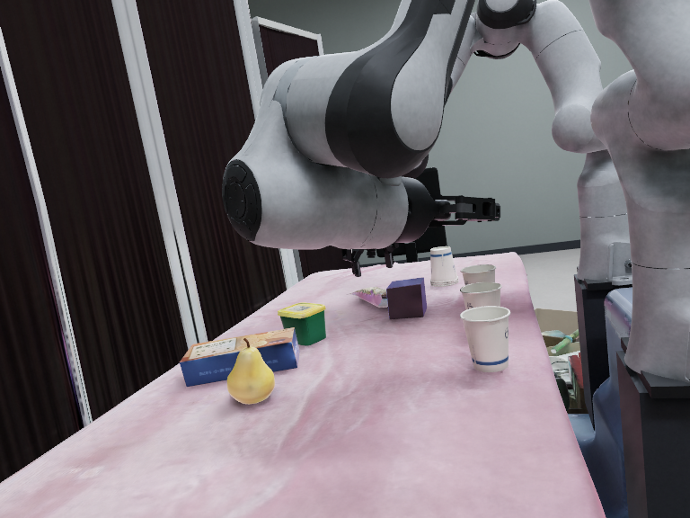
How far away from the viewer does the yellow pear at (x=257, y=377) sit? A rough figure will do.
Answer:
About 30 inches.
Out of the green tub at (x=305, y=333) and the white paper cup at (x=490, y=324), which is closer in?
Answer:
The white paper cup.
Give me the range from the camera to the snack packet at (x=374, y=296). A rough figure will do.
Answer:
About 47 inches.
